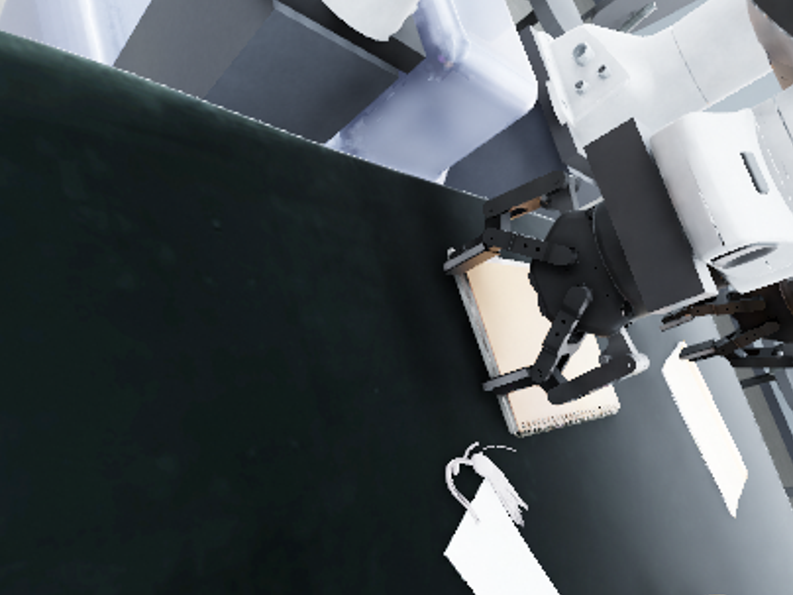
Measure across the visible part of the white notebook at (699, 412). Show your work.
True span ~ 21.1 cm
Opposite edges: (671, 353), (739, 494)
Span in the image = sqrt((739 - 671)**2 + (494 - 353)**2) = 157 px
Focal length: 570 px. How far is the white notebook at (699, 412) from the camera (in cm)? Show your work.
Distance = focal length * true span / span in the image = 570 * 21.1 / 157 = 76.6 cm
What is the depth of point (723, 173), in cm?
24.2
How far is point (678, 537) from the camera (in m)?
0.583
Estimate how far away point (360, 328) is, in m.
0.344
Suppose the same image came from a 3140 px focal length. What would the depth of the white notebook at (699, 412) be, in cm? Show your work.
Distance = focal length * true span / span in the image = 3140 * 21.1 / 157 = 422.0 cm
